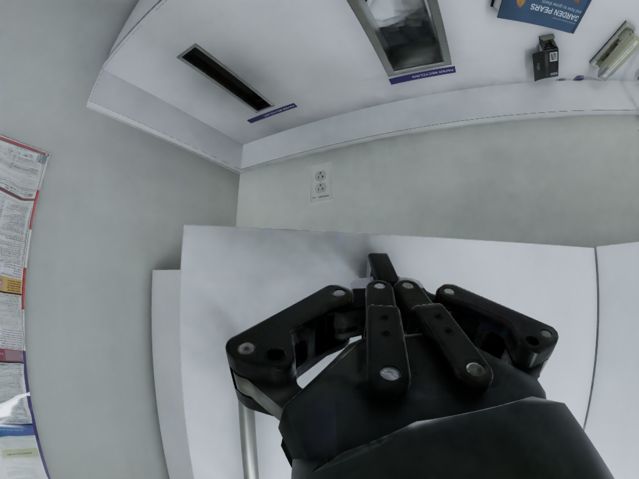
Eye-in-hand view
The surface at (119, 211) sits 607 mm from the camera.
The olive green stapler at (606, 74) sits 371 mm from the camera.
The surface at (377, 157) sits 777 mm from the camera.
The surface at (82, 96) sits 490 mm from the camera.
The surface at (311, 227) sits 845 mm from the camera.
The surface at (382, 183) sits 760 mm from the camera.
